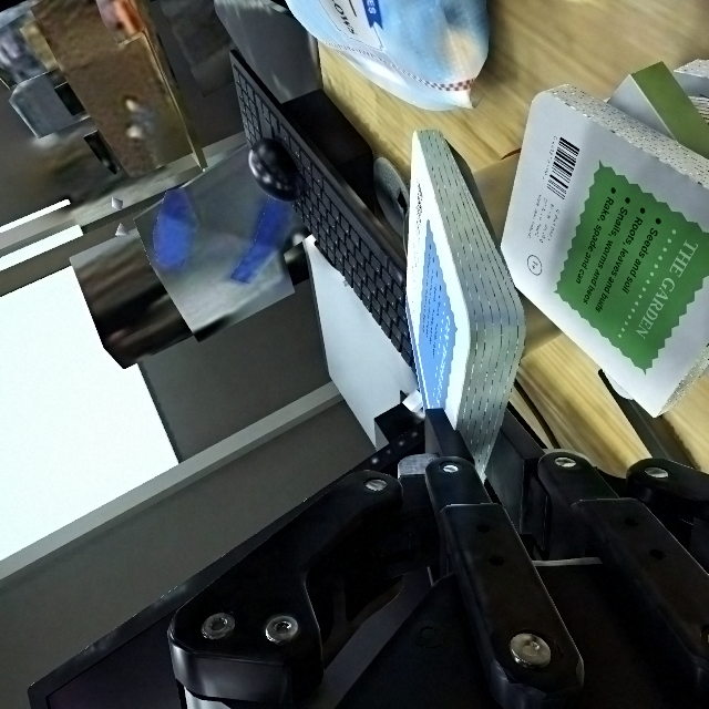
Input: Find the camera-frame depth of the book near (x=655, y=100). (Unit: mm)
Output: 172 mm
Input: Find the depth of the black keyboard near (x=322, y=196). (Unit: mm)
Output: 540 mm
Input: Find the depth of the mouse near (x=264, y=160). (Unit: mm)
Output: 573 mm
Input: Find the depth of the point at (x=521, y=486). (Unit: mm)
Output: 135 mm
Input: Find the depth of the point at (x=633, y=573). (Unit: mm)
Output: 83 mm
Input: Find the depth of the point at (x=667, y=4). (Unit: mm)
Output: 221 mm
